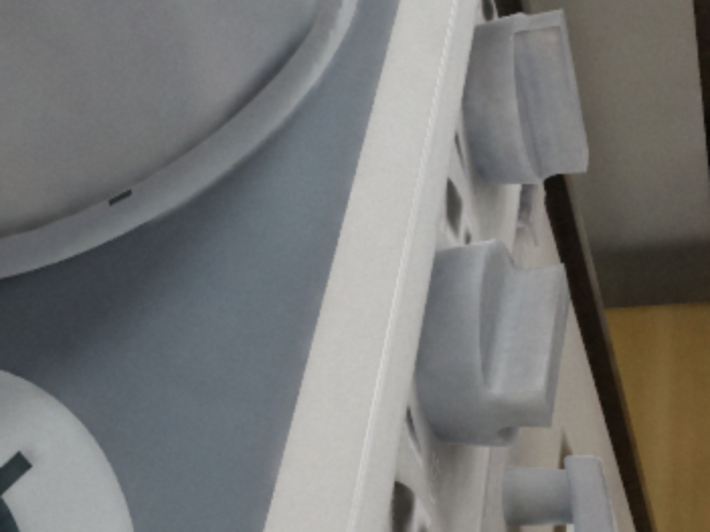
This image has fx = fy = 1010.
The camera is separated from the hob knob at (516, 126) by 8.7 inches.
The spot at pixel (454, 251) lies at roughly 7.5 inches from the camera.
From the lens, the spot at pixel (189, 148) is about 6.3 inches away.
The 3D distance between the spot at pixel (454, 251) and the hob knob at (516, 126) comes to 1.8 inches.
Taking depth into account, the spot at pixel (189, 148) and the spot at pixel (628, 43) are 23.6 inches apart.
